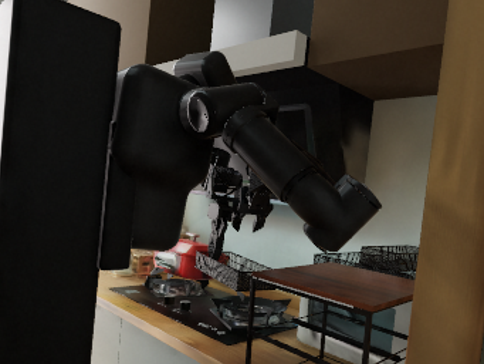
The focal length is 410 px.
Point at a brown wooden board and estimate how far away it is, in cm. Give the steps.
Pixel: (382, 290)
Edge pixels: (269, 268), (410, 299)
Apparent size = √((410 − 269)² + (299 − 268)²) = 144 px
Physical size ≈ 31.6 cm
Distance = focal length × physical size ÷ apparent size = 410 × 31.6 ÷ 144 = 90.0 cm
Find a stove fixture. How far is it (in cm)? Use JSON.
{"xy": [222, 302], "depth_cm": 137.2}
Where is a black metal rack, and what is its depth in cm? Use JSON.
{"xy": [354, 343], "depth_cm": 89.4}
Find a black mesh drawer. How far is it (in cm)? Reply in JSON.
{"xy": [233, 266], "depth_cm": 126.7}
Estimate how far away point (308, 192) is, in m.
0.658
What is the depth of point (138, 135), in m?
0.775
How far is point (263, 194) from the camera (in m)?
0.953
